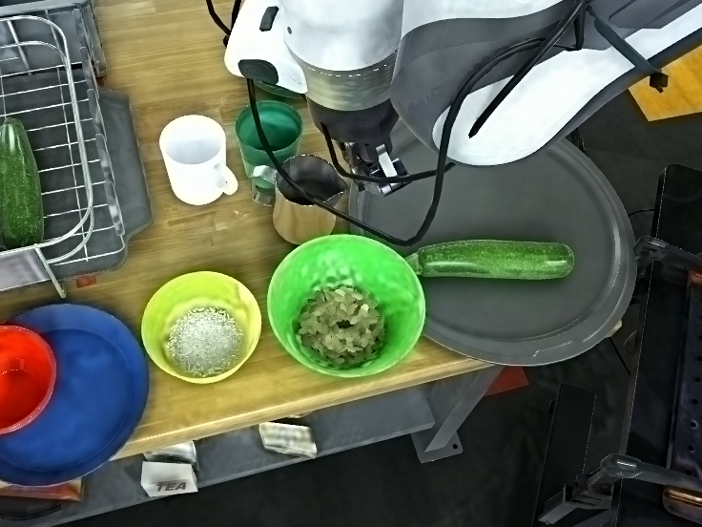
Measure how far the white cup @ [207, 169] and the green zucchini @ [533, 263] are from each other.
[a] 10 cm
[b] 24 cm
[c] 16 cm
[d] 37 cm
d
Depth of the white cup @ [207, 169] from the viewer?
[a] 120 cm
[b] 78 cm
b
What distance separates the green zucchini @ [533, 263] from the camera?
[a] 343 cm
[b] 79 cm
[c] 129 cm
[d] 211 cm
b
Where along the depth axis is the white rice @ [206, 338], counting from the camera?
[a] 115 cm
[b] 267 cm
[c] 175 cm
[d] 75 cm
d
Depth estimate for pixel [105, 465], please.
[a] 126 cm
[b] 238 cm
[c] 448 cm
a
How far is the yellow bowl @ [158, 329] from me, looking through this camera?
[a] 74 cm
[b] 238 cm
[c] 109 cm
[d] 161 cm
a
